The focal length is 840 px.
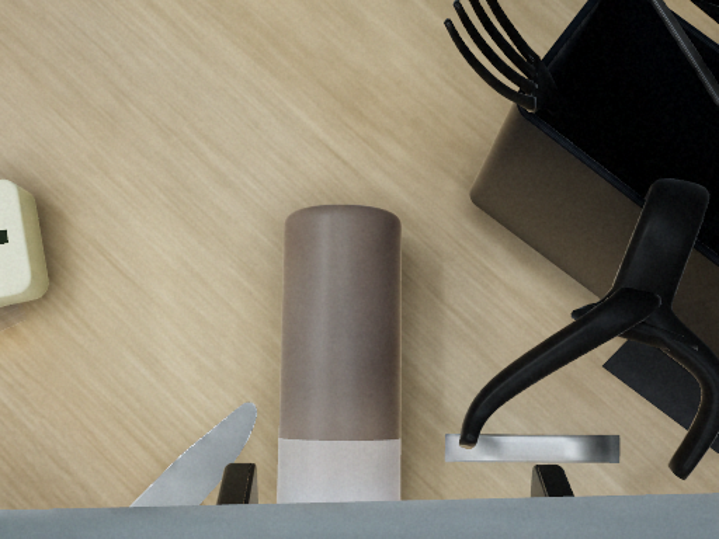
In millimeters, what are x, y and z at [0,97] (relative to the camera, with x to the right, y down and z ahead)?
(-160, -77, 376)

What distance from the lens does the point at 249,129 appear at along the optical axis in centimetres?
37.4

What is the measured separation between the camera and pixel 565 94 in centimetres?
34.8

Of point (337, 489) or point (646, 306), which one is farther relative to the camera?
point (337, 489)

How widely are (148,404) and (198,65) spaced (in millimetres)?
152

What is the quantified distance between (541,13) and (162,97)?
0.577 feet

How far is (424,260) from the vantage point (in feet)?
1.200

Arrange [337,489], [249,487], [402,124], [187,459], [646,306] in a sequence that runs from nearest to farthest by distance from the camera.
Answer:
[249,487] → [646,306] → [337,489] → [187,459] → [402,124]

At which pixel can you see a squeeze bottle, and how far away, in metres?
(322, 421), 0.309 metres

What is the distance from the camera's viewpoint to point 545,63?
26.2 centimetres

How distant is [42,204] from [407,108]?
0.546 ft

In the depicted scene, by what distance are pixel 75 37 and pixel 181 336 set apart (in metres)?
0.145

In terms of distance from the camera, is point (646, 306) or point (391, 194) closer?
point (646, 306)

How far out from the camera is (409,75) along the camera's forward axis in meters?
0.378

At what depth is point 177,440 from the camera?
1.161ft

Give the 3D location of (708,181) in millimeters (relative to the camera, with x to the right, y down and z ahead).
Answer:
(137, -34, 330)

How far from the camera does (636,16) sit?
275 mm

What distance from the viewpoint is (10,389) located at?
35.6 centimetres
